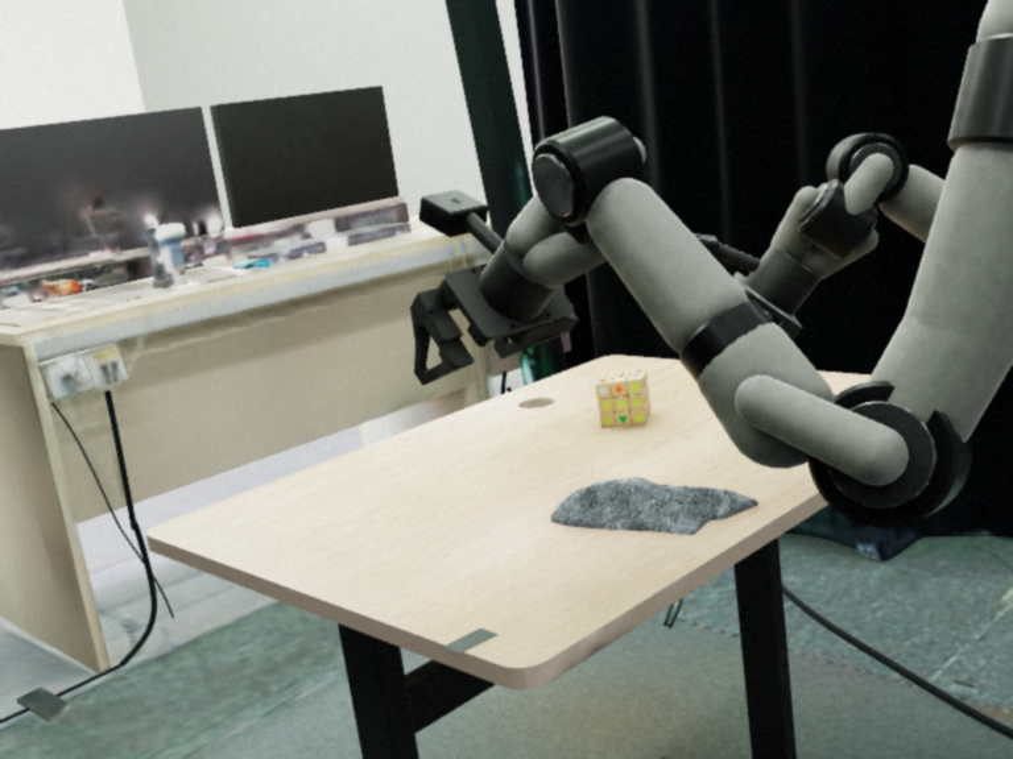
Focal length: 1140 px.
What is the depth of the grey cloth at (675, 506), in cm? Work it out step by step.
Actual size ~ 17.3 cm
Edges: (563, 499), (742, 511)
Size in the image = sqrt((742 - 563)**2 + (511 - 499)**2) = 179 px
Distance from the camera = focal length * actual size / size in the image = 1140 * 17.3 / 179 = 110.2 cm
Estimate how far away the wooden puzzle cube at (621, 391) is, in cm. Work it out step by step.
Actual size ~ 6.9 cm
Edges: (620, 371), (625, 425)
Size in the image = sqrt((625 - 620)**2 + (425 - 371)**2) = 54 px
Distance from the camera = focal length * actual size / size in the image = 1140 * 6.9 / 54 = 145.7 cm
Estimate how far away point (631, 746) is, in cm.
194.1
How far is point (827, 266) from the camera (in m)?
1.069
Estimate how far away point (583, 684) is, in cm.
216.5
